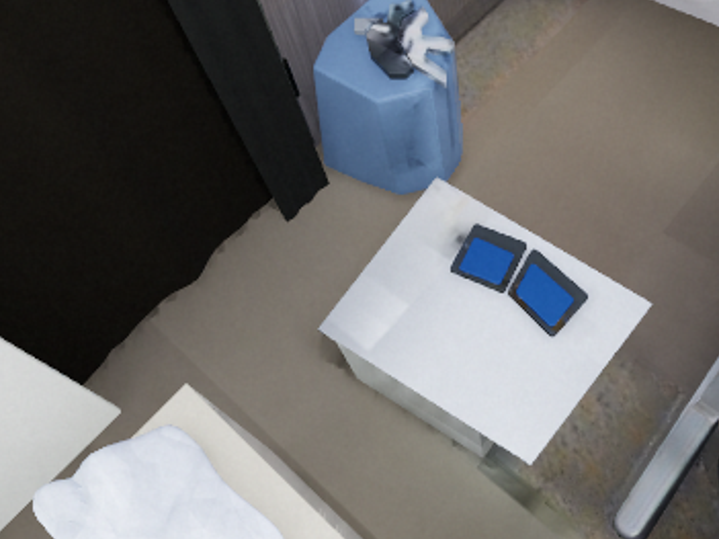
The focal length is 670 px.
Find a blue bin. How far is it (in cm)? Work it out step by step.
Position in the image: (377, 150)
Endpoints: (317, 99), (458, 83)
Size in pixels = sqrt((458 - 317)^2 + (99 - 83)^2) = 142 px
Physical size ≈ 36.3 cm
Depth = focal length * physical size / size in pixels = 670 * 36.3 / 142 = 171.3 cm
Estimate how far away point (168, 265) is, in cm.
169.8
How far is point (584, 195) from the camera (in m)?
1.810
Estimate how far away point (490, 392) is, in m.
1.272
